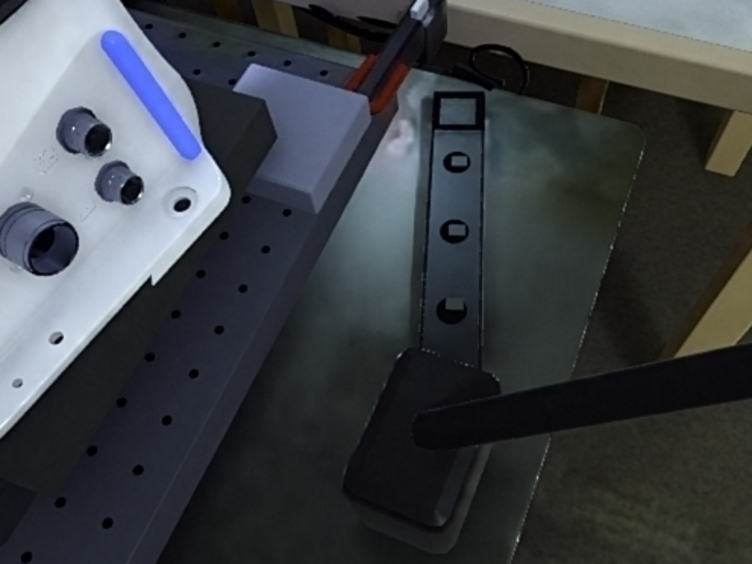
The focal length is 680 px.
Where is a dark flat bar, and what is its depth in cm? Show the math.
Location: (454, 284)
Edge pixels: (426, 228), (483, 230)
Size in pixels = sqrt((483 - 426)^2 + (230 - 228)^2) = 57 px
Real size ≈ 3.1 cm
Depth = focal length * real size / size in pixels = 680 * 3.1 / 57 = 37.0 cm
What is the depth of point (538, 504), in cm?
103.5
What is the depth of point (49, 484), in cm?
27.4
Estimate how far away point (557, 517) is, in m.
1.025
